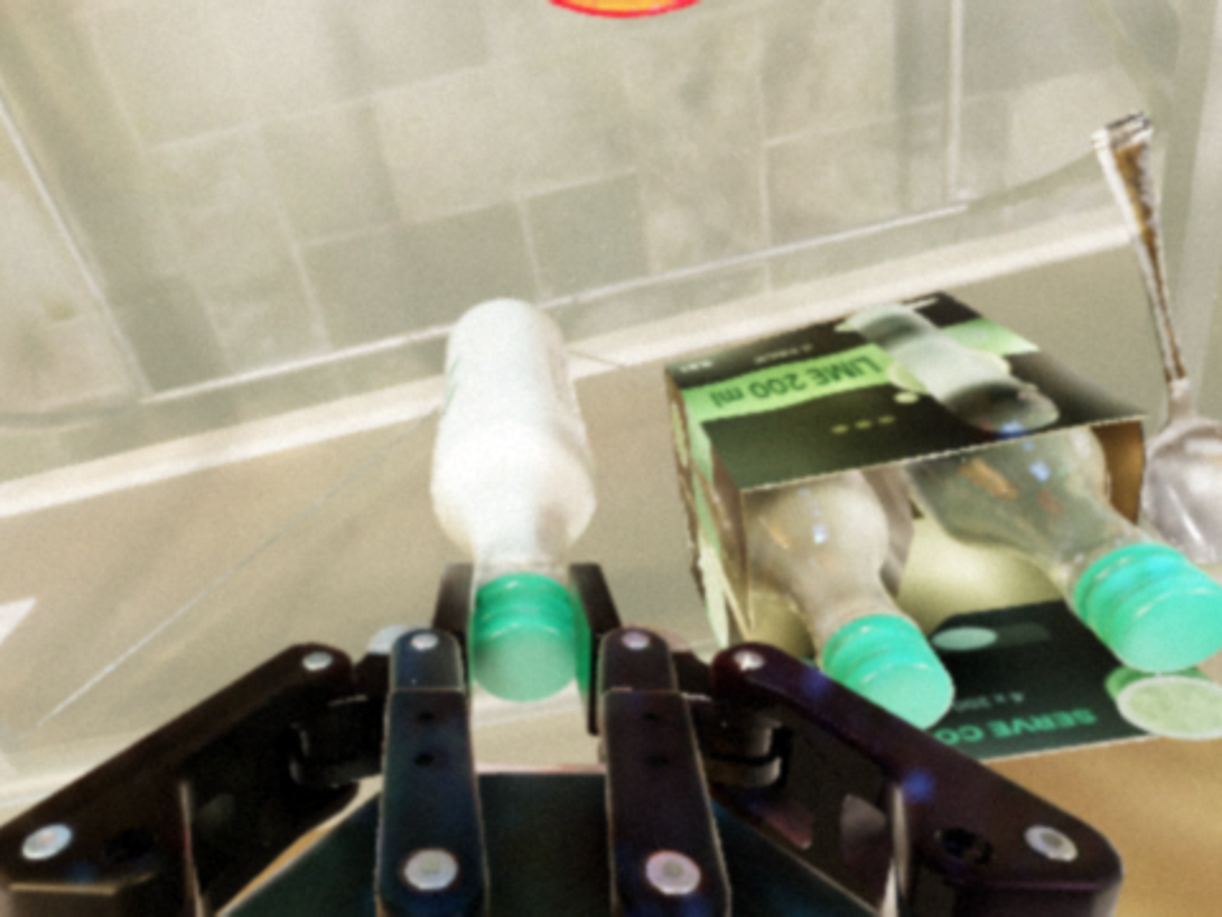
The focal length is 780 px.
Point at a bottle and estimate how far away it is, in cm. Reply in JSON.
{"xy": [518, 383], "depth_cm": 23.3}
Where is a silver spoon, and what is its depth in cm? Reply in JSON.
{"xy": [1202, 477], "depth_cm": 33.5}
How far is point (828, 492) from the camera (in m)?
0.225
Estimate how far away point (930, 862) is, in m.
0.089
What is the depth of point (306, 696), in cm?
12.5
